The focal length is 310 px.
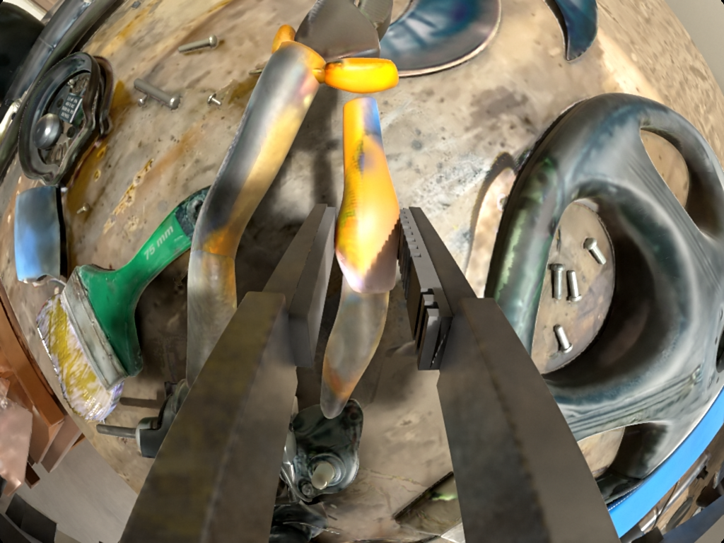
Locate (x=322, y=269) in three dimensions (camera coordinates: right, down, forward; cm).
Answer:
(-0.8, 0.0, 6.3)

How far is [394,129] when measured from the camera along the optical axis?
17.7cm

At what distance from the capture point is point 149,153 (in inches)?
6.85

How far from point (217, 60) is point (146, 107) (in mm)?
65

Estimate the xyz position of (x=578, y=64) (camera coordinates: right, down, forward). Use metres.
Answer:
(0.181, -0.173, 0.173)

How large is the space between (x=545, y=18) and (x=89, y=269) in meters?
0.417

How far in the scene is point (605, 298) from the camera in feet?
0.623

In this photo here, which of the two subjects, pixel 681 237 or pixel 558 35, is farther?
pixel 558 35

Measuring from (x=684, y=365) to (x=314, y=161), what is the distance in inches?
11.02

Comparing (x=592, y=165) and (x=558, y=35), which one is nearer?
(x=592, y=165)

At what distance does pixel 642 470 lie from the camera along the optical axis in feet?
0.540

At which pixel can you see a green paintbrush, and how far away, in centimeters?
(95, 351), 16.5 centimeters

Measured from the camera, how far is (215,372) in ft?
0.096

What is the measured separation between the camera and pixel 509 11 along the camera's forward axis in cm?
16.9

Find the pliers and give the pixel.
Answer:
(306, 56)

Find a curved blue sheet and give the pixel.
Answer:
(37, 211)

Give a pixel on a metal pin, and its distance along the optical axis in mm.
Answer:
(170, 99), 162 mm

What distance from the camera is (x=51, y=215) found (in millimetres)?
162

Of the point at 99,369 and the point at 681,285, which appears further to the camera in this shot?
the point at 99,369

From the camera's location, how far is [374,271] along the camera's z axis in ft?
0.279

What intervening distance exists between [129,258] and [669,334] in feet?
1.238

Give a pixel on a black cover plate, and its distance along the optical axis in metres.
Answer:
(46, 170), 0.160 metres
